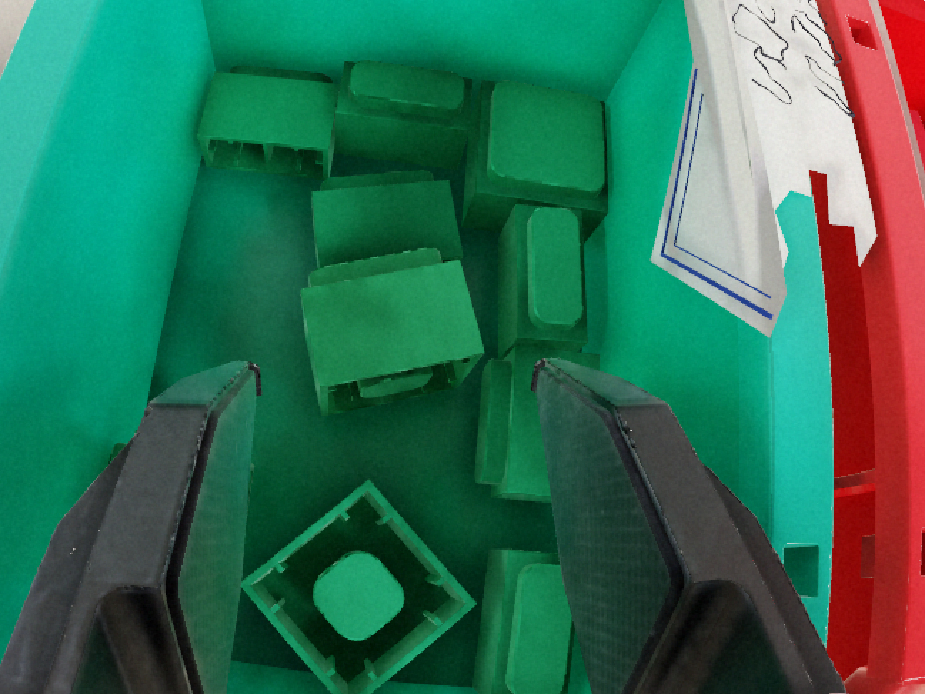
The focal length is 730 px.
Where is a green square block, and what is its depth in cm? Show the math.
Location: (383, 323)
Edges: (307, 344), (473, 311)
Apparent span = √((473 − 307)² + (344 − 311)²) = 169 px
Physical span ≈ 3.1 cm
Depth = focal length × physical span / apparent span = 730 × 3.1 / 169 = 13.4 cm
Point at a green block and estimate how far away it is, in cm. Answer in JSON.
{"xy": [269, 140], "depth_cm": 16.2}
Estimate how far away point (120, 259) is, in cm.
12.8
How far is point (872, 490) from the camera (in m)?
0.097
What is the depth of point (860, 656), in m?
0.091
